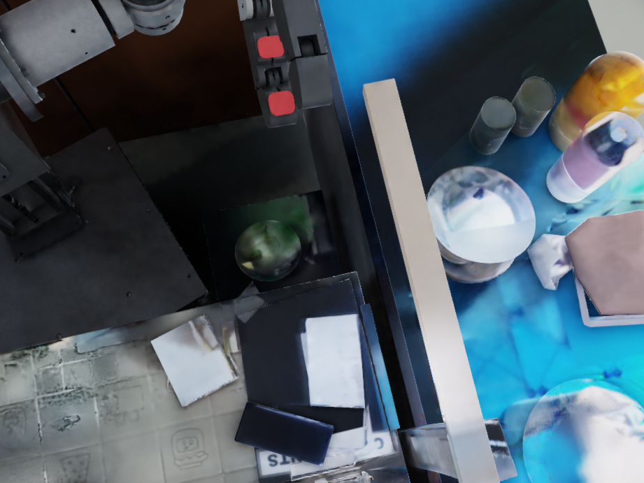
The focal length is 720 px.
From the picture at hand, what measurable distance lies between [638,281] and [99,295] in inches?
47.75

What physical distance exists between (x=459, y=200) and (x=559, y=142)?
347mm

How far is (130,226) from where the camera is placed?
179.7 cm

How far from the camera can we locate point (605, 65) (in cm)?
139.1

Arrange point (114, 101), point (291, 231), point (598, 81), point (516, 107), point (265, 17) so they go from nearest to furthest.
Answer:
point (265, 17), point (598, 81), point (516, 107), point (291, 231), point (114, 101)

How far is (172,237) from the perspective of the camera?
1793mm

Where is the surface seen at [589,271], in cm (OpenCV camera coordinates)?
(54.8, 6.2, 147.0)

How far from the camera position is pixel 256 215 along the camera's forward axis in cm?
176.0

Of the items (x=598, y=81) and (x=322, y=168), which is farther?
(x=322, y=168)

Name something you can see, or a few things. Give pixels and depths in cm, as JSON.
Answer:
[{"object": "dark blue rectangular slab", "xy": [266, 433], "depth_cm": 124.8}, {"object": "white paper", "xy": [329, 380], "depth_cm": 127.9}, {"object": "black clipboard", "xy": [280, 373], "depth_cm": 128.4}, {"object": "white plate", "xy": [598, 446], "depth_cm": 142.6}, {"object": "white notepad", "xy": [194, 351], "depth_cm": 128.7}, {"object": "small white bag", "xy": [552, 261], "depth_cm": 148.8}]

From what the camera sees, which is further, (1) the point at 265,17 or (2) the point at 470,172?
(2) the point at 470,172

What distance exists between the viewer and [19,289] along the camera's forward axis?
174.9 cm

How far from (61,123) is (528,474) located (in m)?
1.527

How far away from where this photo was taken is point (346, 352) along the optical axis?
1294mm

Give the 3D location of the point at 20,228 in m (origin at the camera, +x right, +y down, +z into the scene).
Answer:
(-0.717, -0.032, 1.733)

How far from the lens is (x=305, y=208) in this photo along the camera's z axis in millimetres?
1768

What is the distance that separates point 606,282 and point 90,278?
1.179m

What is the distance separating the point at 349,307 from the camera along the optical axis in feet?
4.325
